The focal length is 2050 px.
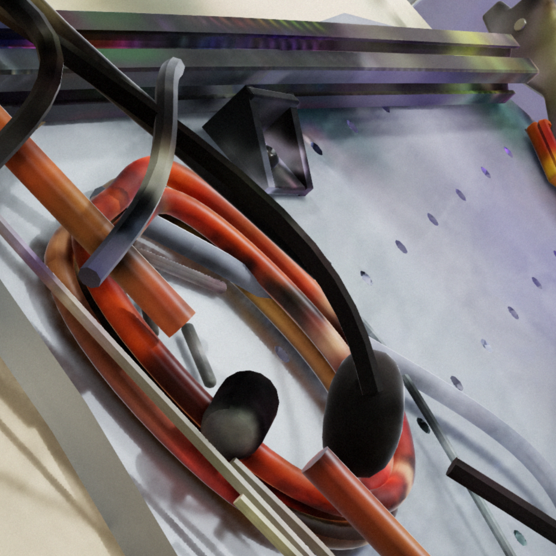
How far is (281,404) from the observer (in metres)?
0.501

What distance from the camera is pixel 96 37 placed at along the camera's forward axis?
1.696 ft

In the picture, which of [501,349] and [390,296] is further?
[501,349]

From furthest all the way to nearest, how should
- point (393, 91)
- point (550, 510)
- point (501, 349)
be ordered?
point (393, 91), point (501, 349), point (550, 510)

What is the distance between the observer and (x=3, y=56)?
0.462 metres

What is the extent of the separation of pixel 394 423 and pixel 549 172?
34.5 cm

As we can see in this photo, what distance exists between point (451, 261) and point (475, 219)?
0.048 meters

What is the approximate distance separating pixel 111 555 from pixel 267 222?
81 millimetres

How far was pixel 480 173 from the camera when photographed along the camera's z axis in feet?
2.409

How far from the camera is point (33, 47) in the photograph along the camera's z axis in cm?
49.2

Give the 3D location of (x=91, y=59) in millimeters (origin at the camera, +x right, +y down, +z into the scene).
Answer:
(-41, -48, 448)

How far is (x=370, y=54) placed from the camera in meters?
0.657

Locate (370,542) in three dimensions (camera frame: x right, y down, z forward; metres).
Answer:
(0.020, 0.057, 0.441)

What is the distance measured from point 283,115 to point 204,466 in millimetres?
174

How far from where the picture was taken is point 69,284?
445 millimetres

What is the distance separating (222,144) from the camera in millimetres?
574

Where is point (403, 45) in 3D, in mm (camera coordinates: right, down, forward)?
(43, -80, 703)

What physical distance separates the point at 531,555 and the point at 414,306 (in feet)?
0.295

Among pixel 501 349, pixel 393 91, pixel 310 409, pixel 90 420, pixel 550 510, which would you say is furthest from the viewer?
pixel 393 91

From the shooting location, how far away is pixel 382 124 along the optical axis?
69.0cm

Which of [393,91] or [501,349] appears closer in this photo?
[501,349]

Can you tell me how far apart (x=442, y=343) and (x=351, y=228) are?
1.71 inches
